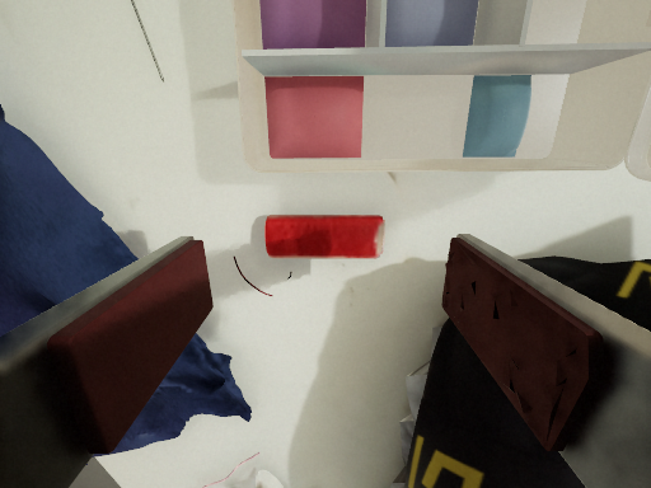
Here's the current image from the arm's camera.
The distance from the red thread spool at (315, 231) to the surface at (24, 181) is 114 millimeters.
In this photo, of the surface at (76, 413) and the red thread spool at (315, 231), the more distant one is the red thread spool at (315, 231).
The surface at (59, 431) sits 38 millimeters from the camera.
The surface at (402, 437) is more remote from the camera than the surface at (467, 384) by 35 millimeters.
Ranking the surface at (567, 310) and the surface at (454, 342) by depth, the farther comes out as the surface at (454, 342).
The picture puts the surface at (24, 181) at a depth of 110 millimeters.
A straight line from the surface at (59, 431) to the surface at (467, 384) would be 114 millimeters long.
